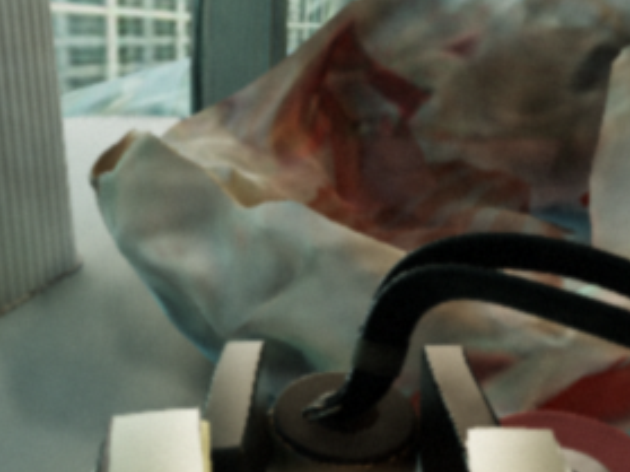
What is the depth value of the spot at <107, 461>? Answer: 3.0 in
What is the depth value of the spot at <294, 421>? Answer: 5.1 in
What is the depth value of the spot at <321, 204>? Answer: 16.1 in
